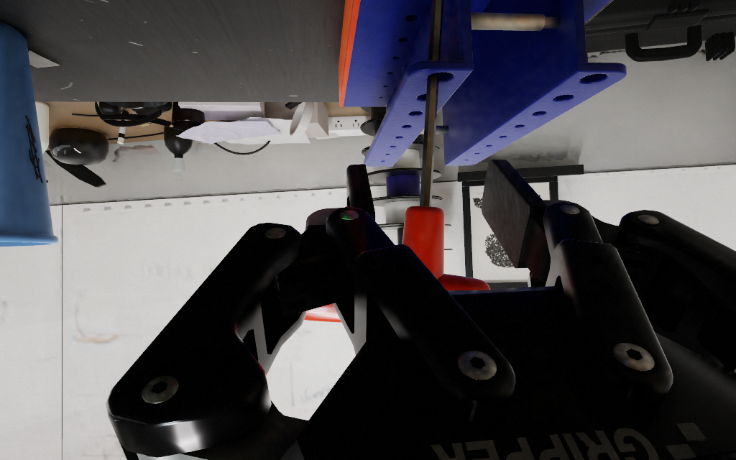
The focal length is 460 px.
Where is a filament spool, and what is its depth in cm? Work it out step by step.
Position in the image: (412, 180)
Endpoints: (394, 169), (396, 197)
Span in pixels = sqrt((396 - 394)**2 + (197 - 169)**2) = 28 px
True span ~ 6.8 cm
Distance = focal length * true span / span in pixels = 460 * 6.8 / 28 = 111.7 cm
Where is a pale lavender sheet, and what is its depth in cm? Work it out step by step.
Position in the image: (223, 129)
Endpoints: (182, 132), (281, 132)
Span in pixels = 281 - 182 = 99 px
True span ~ 23.4 cm
Distance = focal length * true span / span in pixels = 460 * 23.4 / 99 = 108.7 cm
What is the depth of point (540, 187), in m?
1.279
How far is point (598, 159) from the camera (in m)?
1.286
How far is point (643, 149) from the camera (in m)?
1.265
